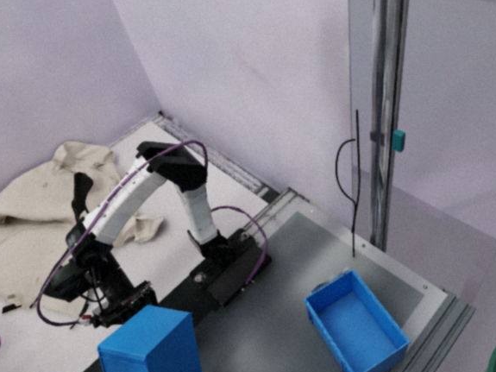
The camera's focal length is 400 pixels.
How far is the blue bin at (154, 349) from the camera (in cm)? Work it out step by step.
Actual size ≈ 17.4 cm
Edges: (102, 370), (198, 353)
Apparent size = √((198 - 102)² + (370 - 353)²) = 97 px
Distance from the camera = focal length · actual size / apparent size = 400 · 17.4 / 97 = 71.8 cm
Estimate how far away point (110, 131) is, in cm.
158.0
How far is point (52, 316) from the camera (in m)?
1.108
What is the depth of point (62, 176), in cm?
141.9
